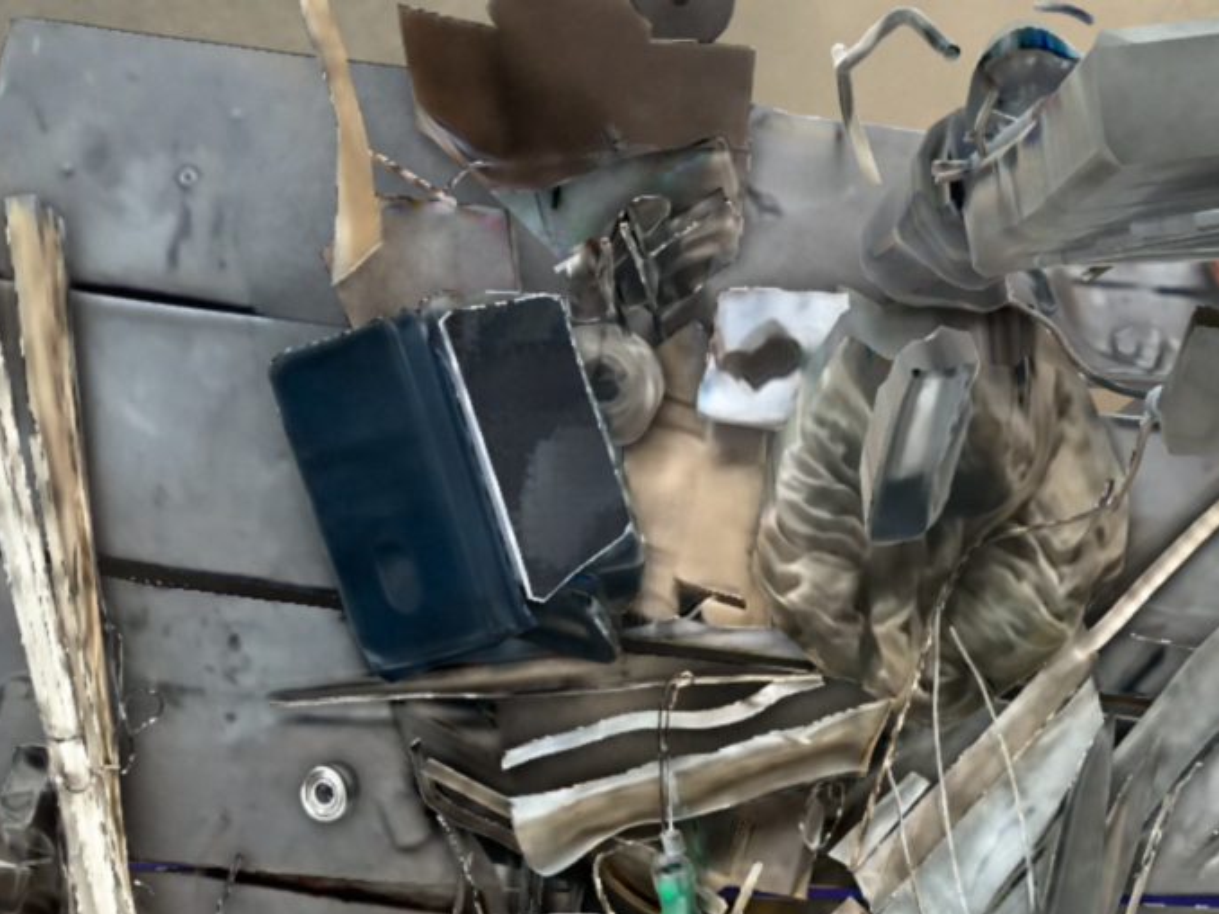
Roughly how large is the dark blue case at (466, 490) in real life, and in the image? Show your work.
Real span ≈ 17.8 cm
Edges: (405, 307), (514, 634)
Apparent span = √((514 - 405)² + (634 - 307)²) = 345 px
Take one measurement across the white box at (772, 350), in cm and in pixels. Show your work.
Real span ≈ 7.7 cm
Edges: (757, 428), (785, 290)
Apparent span = √((785 - 757)² + (428 - 290)²) = 141 px
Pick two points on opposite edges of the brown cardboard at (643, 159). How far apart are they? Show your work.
Real span ≈ 16.5 cm
Edges: (453, 159), (749, 159)
Apparent span = 749 - 453 = 296 px
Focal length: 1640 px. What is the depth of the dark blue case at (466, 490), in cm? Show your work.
Depth = focal length × real span / apparent span = 1640 × 17.8 / 345 = 84.6 cm
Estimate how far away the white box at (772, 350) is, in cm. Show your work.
Depth = focal length × real span / apparent span = 1640 × 7.7 / 141 = 89.6 cm
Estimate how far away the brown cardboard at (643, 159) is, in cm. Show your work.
Depth = focal length × real span / apparent span = 1640 × 16.5 / 296 = 91.4 cm
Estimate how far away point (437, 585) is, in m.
0.868
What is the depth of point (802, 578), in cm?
86.4
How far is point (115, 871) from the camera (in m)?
0.858
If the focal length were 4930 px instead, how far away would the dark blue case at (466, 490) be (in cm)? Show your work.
Depth = focal length × real span / apparent span = 4930 × 17.8 / 345 = 254.4 cm
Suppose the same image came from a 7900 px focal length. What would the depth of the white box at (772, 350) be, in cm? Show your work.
Depth = focal length × real span / apparent span = 7900 × 7.7 / 141 = 431.4 cm
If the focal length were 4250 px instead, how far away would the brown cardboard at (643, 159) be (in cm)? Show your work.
Depth = focal length × real span / apparent span = 4250 × 16.5 / 296 = 236.9 cm
